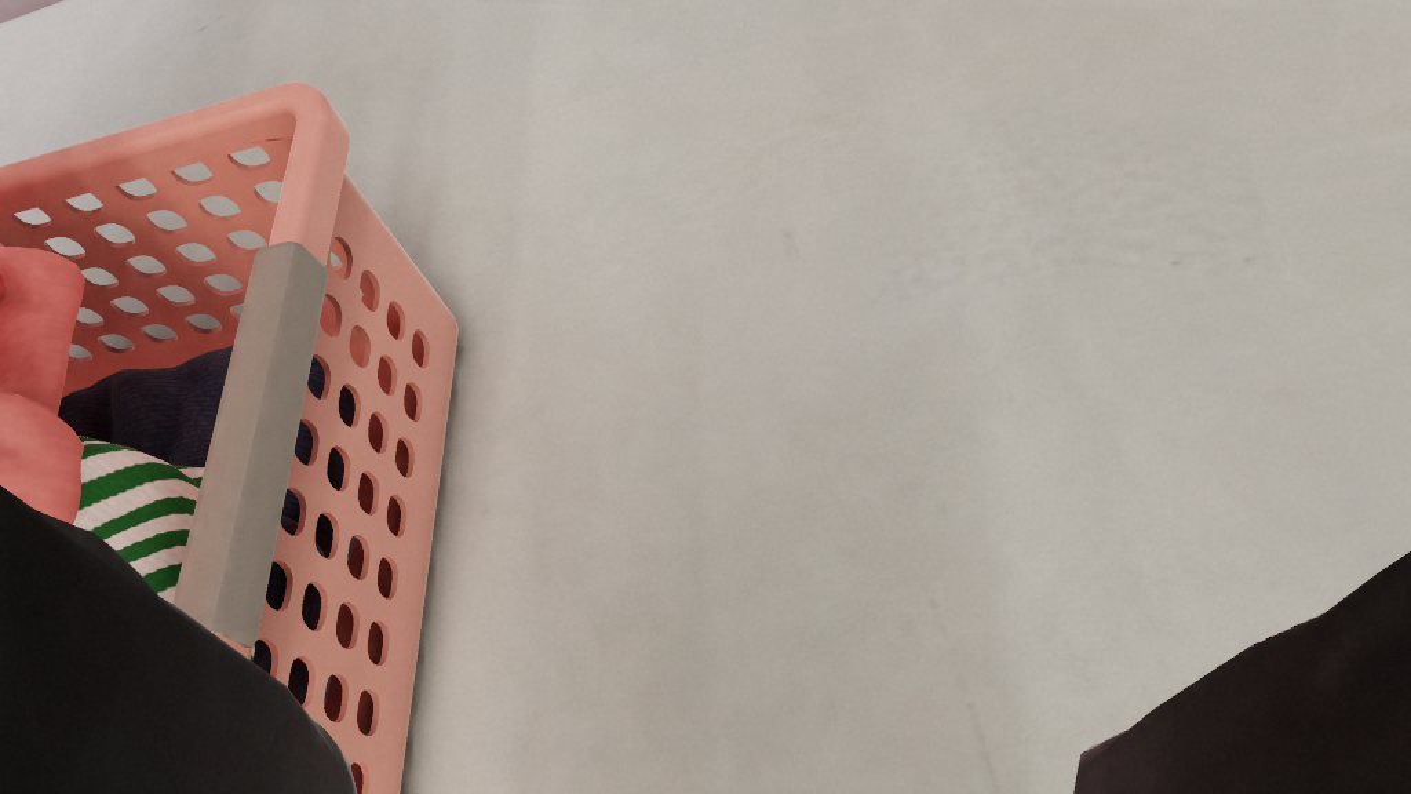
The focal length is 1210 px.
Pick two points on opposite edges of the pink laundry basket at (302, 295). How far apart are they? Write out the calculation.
True size ≈ 15.3 cm
Edge pixels: (134, 126), (417, 654)
Size in the image = √((417 − 134)² + (654 − 126)²) = 599 px
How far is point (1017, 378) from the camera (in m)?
0.294
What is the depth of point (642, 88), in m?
0.389
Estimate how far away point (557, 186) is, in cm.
38.1
